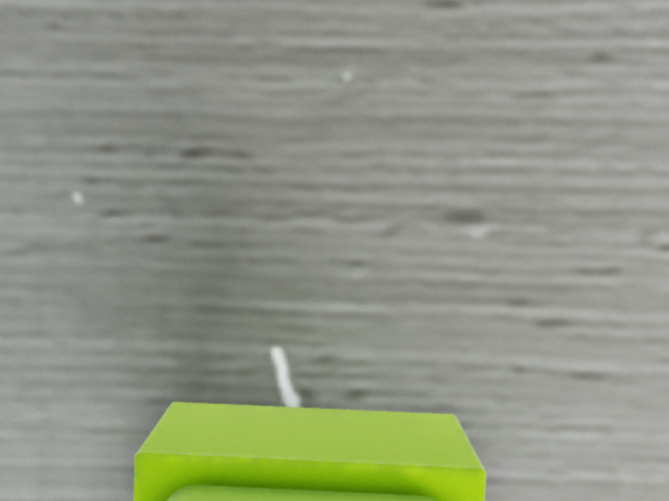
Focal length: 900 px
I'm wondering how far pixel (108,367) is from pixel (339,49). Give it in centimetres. 5.7 cm
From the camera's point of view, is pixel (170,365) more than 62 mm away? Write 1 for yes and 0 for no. 1
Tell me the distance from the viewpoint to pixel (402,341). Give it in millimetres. 132 mm
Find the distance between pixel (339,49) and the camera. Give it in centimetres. 12.8 cm
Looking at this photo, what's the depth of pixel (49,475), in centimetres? 13.3 cm
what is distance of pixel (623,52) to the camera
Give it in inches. 5.1 in
